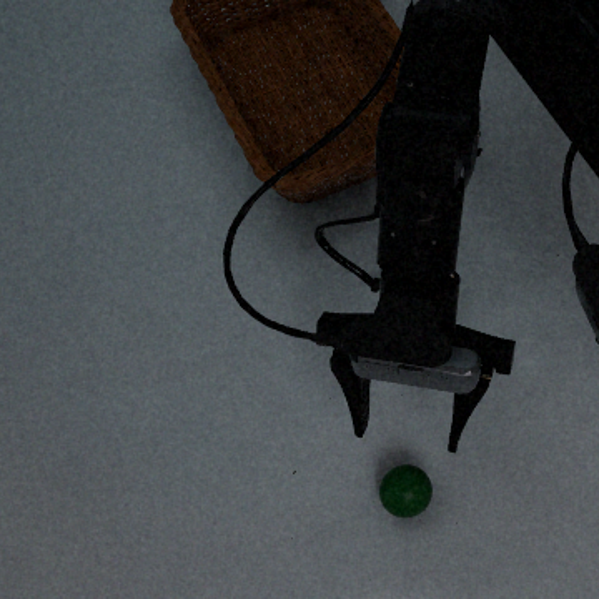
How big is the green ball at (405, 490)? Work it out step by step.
Actual span ≈ 4.2 cm
Endpoints: (386, 510), (424, 472)
Span in pixels = √((424 - 386)² + (510 - 472)²) = 54 px
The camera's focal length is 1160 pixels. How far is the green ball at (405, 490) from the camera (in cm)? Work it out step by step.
Depth = focal length · actual span / span in pixels = 1160 · 4.2 / 54 = 90.2 cm
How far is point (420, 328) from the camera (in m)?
0.770
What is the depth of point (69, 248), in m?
1.095
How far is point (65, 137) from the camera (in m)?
1.170
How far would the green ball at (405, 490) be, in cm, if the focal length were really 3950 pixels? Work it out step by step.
Depth = focal length · actual span / span in pixels = 3950 · 4.2 / 54 = 307.2 cm
